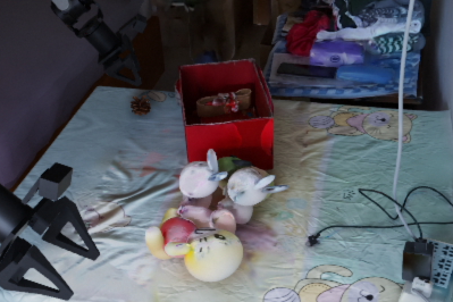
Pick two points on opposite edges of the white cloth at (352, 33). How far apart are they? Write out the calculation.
Physical size ≈ 21.2 cm
Edge pixels: (319, 31), (396, 36)
Size in pixels = √((396 − 319)² + (36 − 31)²) = 77 px
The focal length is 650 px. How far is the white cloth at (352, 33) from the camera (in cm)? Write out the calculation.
Distance = focal length × physical size / size in pixels = 650 × 21.2 / 77 = 179.0 cm
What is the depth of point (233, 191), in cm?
115.2
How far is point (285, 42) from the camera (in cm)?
191.0
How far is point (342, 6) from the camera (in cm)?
186.2
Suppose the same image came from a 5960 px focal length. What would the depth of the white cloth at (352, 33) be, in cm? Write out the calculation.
Distance = focal length × physical size / size in pixels = 5960 × 21.2 / 77 = 1640.9 cm
